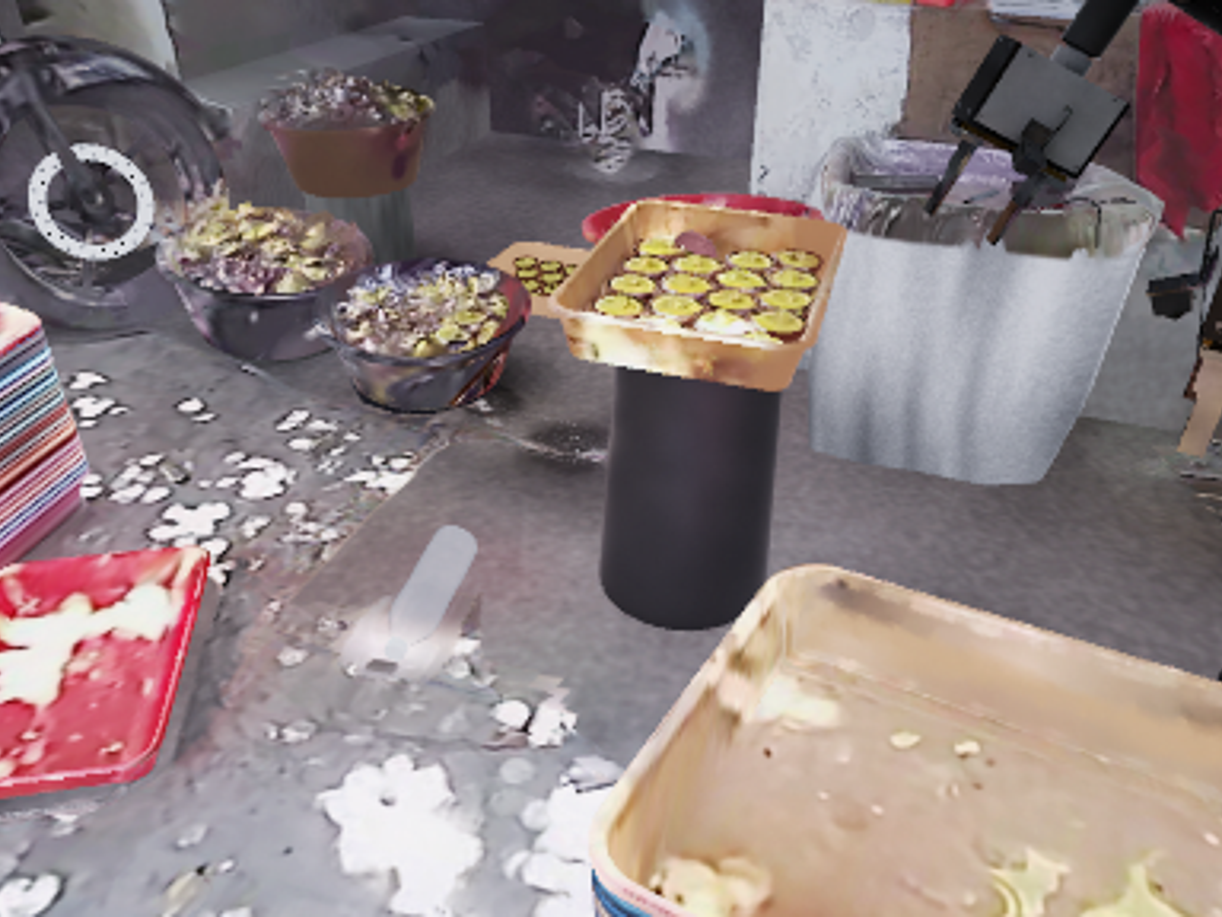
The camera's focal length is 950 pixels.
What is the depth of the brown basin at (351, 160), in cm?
230.4
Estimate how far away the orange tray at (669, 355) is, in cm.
120.1
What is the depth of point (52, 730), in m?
1.266
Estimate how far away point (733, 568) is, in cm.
138.3
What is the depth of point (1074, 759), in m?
0.635
